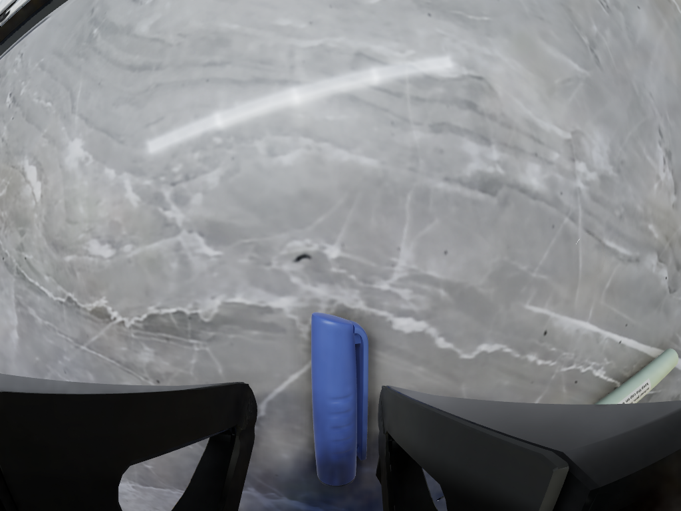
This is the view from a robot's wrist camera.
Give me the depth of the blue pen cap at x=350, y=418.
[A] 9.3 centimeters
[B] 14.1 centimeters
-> A
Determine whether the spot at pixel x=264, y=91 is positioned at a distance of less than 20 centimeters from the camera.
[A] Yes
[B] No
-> A
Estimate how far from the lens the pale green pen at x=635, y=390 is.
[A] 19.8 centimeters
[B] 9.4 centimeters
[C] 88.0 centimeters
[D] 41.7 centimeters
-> B
